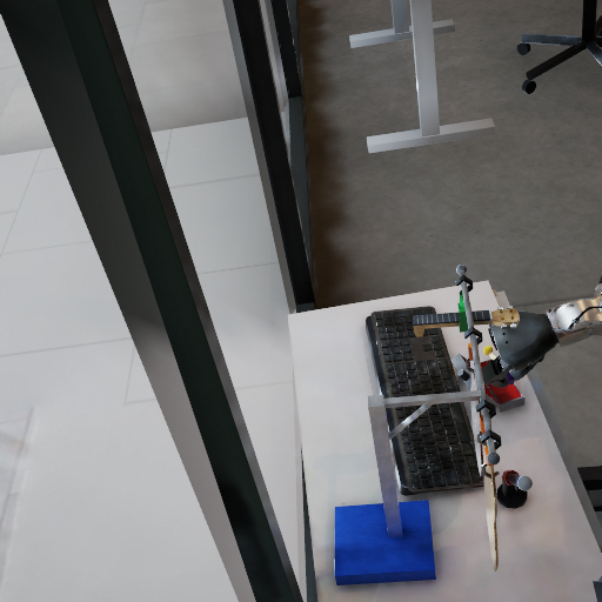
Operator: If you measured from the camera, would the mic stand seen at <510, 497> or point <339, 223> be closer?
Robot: The mic stand seen at <510, 497>.
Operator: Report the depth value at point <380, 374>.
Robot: About 157 cm.
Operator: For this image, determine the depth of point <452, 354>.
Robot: About 161 cm.
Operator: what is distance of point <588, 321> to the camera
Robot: About 134 cm.
